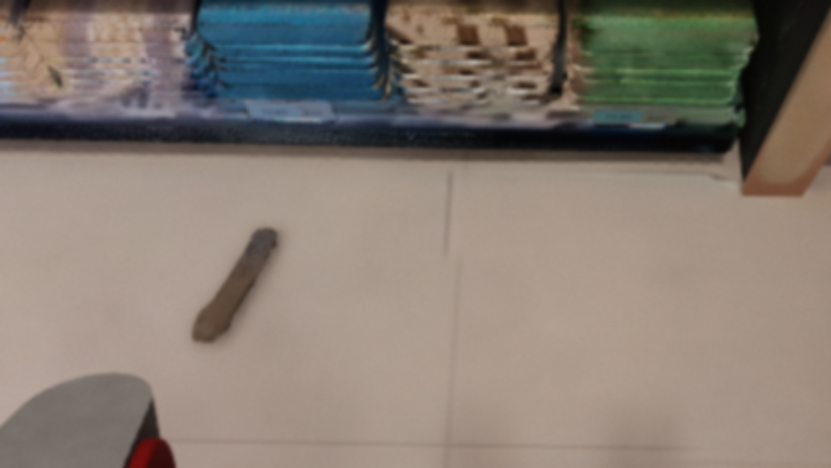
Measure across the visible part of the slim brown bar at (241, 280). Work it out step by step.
Real size ≈ 14.8 cm
Opposite edges: (199, 341), (275, 231)
Size in pixels = √((275 - 199)² + (341 - 231)²) = 134 px
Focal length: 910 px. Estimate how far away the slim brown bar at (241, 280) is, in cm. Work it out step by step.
Depth = focal length × real size / size in pixels = 910 × 14.8 / 134 = 100.5 cm
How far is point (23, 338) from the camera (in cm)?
102.6
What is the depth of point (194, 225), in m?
1.10
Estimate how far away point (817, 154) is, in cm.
102.4
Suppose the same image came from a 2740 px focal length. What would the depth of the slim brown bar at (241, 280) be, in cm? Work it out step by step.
Depth = focal length × real size / size in pixels = 2740 × 14.8 / 134 = 302.6 cm
